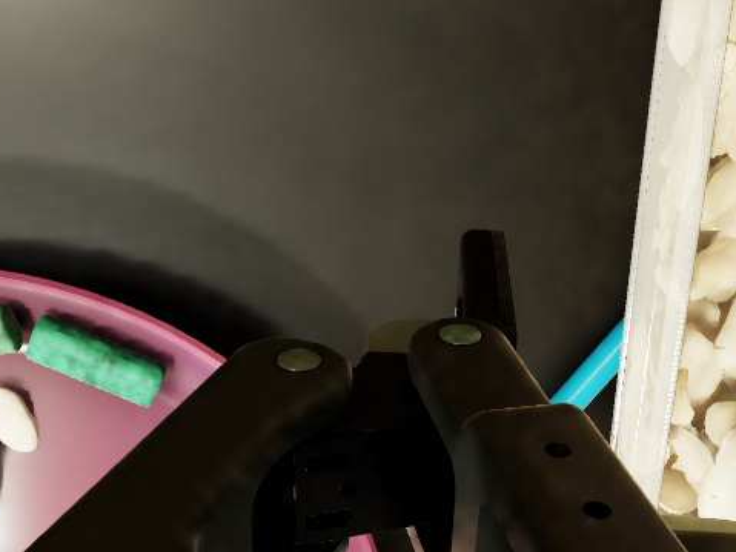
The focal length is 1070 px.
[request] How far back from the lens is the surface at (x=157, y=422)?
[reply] 24.9cm
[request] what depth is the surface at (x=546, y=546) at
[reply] 8.4cm
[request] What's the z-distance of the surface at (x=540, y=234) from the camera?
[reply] 23.5cm
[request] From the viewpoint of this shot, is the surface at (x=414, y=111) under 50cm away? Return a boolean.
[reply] true
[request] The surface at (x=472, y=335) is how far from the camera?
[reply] 12.3cm
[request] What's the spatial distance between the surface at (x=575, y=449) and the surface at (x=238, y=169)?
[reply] 14.7cm
